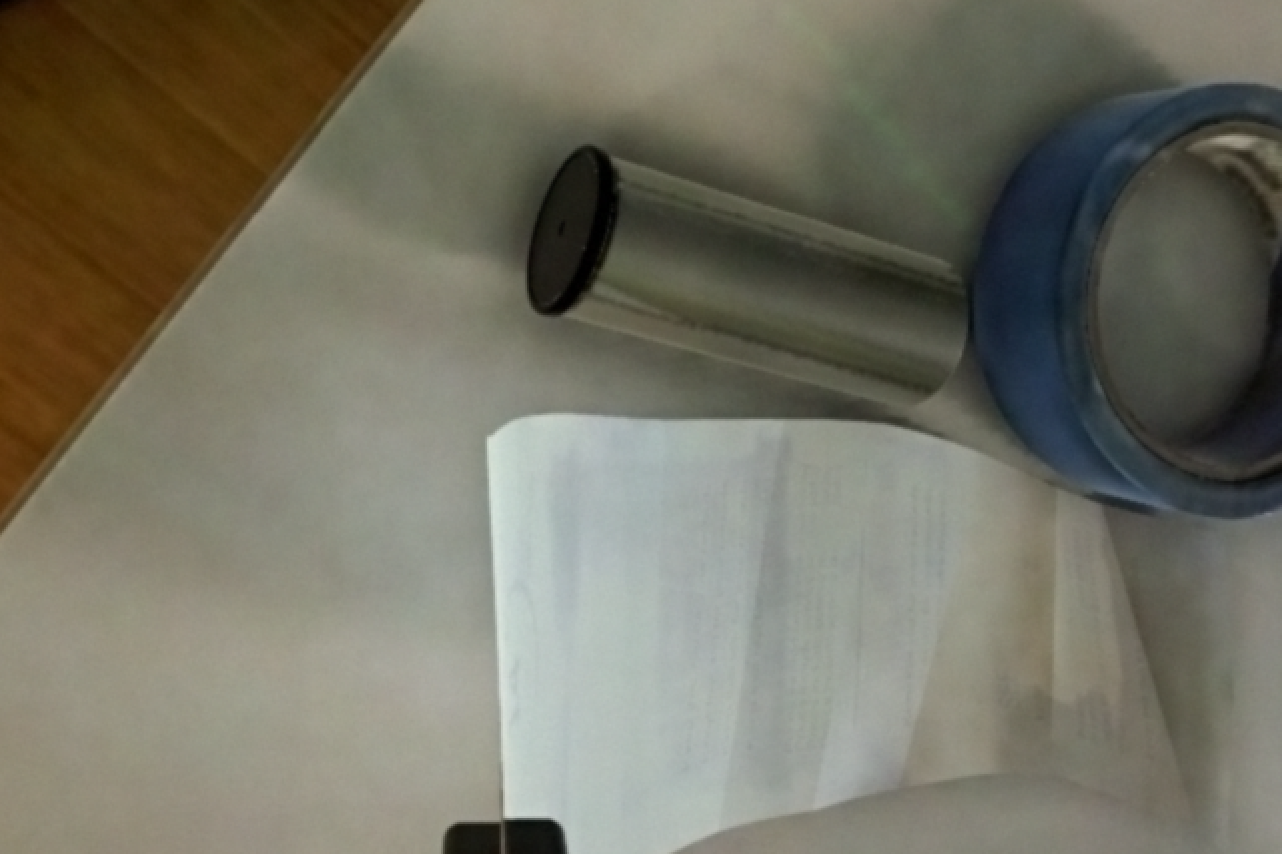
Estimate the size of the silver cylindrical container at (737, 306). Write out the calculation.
Physical size ≈ 8.7 cm
Edges: (535, 219), (958, 360)
Apparent size = sqrt((958 - 535)^2 + (360 - 219)^2) = 446 px
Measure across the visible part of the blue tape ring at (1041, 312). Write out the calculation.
Physical size ≈ 9.3 cm
Edges: (1190, 86), (1190, 514)
Apparent size = 514 - 86 = 428 px
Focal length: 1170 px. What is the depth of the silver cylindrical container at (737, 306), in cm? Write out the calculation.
Distance from the camera = focal length * physical size / apparent size = 1170 * 8.7 / 446 = 22.8 cm
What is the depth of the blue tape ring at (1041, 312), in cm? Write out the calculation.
Distance from the camera = focal length * physical size / apparent size = 1170 * 9.3 / 428 = 25.4 cm
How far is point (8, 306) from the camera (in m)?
0.88
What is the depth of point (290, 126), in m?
0.94
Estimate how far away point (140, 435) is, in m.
0.22
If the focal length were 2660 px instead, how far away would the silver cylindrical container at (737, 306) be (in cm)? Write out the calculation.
Distance from the camera = focal length * physical size / apparent size = 2660 * 8.7 / 446 = 51.9 cm
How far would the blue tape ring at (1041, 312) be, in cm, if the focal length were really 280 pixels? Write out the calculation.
Distance from the camera = focal length * physical size / apparent size = 280 * 9.3 / 428 = 6.1 cm
